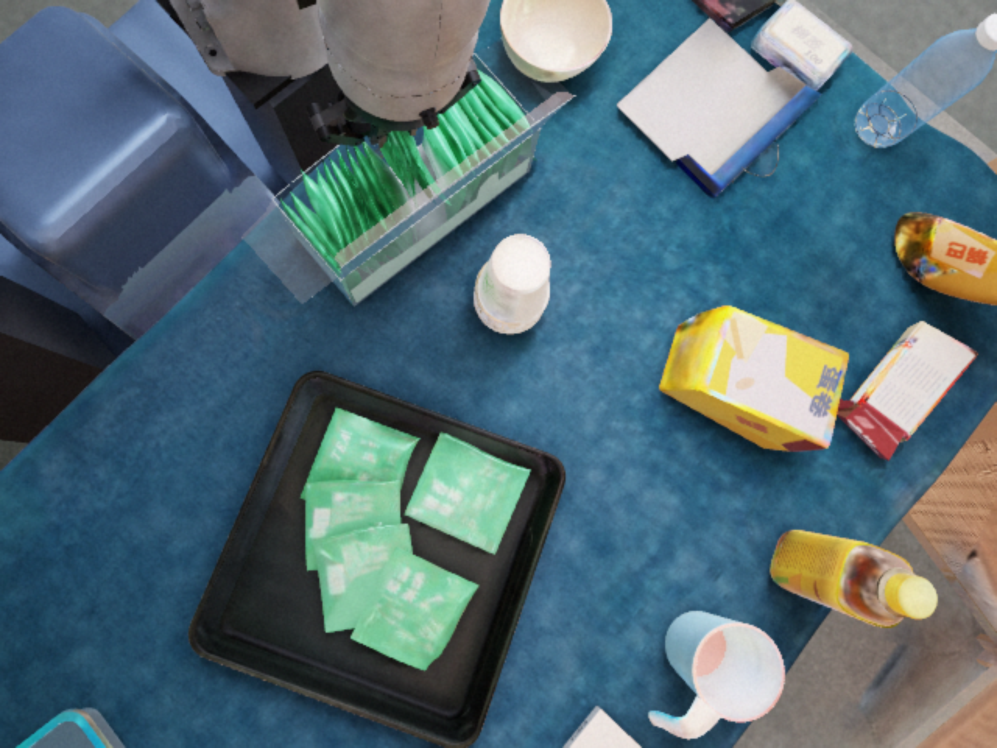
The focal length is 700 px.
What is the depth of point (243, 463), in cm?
68.5
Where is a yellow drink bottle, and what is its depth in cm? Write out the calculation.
Location: (866, 571)
Edge pixels: (830, 607), (857, 541)
Apparent span = sqrt((857 - 830)**2 + (607 - 541)**2) = 71 px
Physical span ~ 5.9 cm
Depth = focal length * physical span / apparent span = 700 * 5.9 / 71 = 58.2 cm
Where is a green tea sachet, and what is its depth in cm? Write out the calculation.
Location: (362, 508)
Edge pixels: (305, 525), (397, 525)
Apparent span = 397 - 305 = 92 px
Physical span ~ 8.6 cm
Depth = focal length * physical span / apparent span = 700 * 8.6 / 92 = 65.4 cm
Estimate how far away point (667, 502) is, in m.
0.71
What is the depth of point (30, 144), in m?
0.69
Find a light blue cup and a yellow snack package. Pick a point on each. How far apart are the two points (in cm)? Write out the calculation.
Light blue cup: pixel (728, 664), depth ~ 67.0 cm
Yellow snack package: pixel (748, 396), depth ~ 66.1 cm
Offset in the image plane ~ 25.6 cm
Depth offset = 67.0 - 66.1 = 0.9 cm
Total distance = sqrt(offset in the image plane**2 + depth offset**2) = sqrt(25.6**2 + 0.9**2) = 25.6 cm
